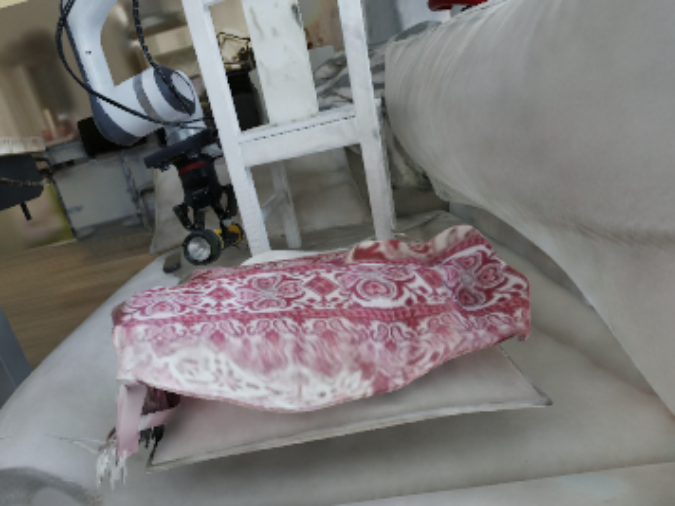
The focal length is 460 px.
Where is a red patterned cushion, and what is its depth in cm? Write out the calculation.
Pixel: (450, 294)
Opposite edges: (117, 393), (500, 256)
Size in pixels = √((500 − 117)² + (393 − 256)²) = 407 px
Real size ≈ 34.2 cm
Distance = focal length × real size ÷ size in pixels = 460 × 34.2 ÷ 407 = 38.7 cm
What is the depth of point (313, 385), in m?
0.35
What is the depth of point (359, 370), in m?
0.36
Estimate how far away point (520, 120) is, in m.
0.42
